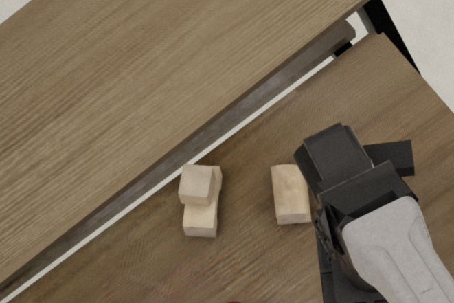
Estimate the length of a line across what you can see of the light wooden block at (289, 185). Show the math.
Real span ≈ 5.6 cm
Edge pixels: (287, 164), (294, 223)
Apparent span = √((294 − 287)² + (223 − 164)²) = 59 px
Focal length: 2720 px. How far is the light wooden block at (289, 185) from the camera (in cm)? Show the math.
Distance = focal length × real span ÷ apparent span = 2720 × 5.6 ÷ 59 = 258.2 cm
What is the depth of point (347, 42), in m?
2.647
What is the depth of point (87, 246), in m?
2.574
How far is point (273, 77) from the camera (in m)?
2.621
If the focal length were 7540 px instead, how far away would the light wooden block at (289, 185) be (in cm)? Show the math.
Distance = focal length × real span ÷ apparent span = 7540 × 5.6 ÷ 59 = 715.7 cm
